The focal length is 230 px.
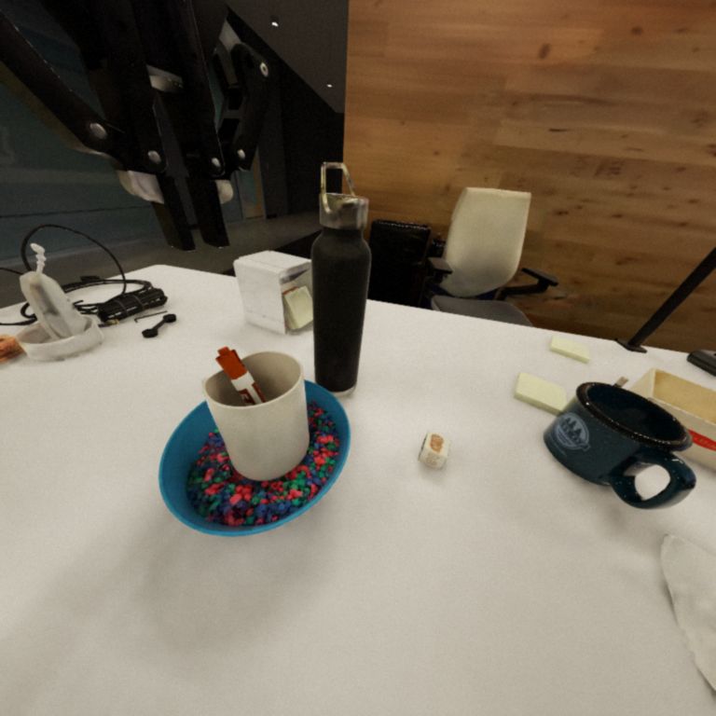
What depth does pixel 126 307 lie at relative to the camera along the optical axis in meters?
0.50

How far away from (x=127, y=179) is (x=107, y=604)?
0.30 metres

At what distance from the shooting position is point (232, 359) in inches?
7.99

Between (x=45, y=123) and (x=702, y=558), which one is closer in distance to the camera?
(x=45, y=123)

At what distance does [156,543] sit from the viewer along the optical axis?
0.704ft

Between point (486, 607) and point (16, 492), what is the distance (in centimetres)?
46.3

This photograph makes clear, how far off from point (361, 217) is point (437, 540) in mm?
341

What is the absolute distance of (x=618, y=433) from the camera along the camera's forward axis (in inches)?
10.15

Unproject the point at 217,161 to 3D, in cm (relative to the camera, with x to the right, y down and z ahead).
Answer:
(-8.1, -11.3, 13.5)

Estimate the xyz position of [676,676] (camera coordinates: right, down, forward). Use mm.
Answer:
(245, 245, 180)

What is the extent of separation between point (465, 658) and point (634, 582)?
0.621 ft

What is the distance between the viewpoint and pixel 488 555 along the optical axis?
0.756 ft

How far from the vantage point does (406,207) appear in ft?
5.83

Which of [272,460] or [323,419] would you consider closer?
[272,460]

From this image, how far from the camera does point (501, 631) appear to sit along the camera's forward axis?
190 millimetres

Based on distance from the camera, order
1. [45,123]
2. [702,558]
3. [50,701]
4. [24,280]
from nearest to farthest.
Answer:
1. [45,123]
2. [50,701]
3. [702,558]
4. [24,280]

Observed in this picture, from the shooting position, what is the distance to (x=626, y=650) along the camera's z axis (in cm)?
18.8
